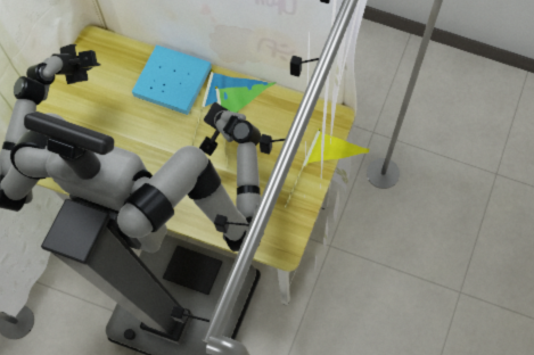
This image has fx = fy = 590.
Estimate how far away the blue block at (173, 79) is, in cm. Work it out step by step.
True span ≈ 20.4 cm
Edges: (143, 69), (200, 89)
Span in the image = √((200 − 143)² + (89 − 69)²) = 60 px
Depth = focal length × true span / span in the image = 590 × 20.4 / 60 = 200.6 cm
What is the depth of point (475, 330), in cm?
251.9
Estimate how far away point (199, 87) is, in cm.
196.7
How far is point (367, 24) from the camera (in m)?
2.948
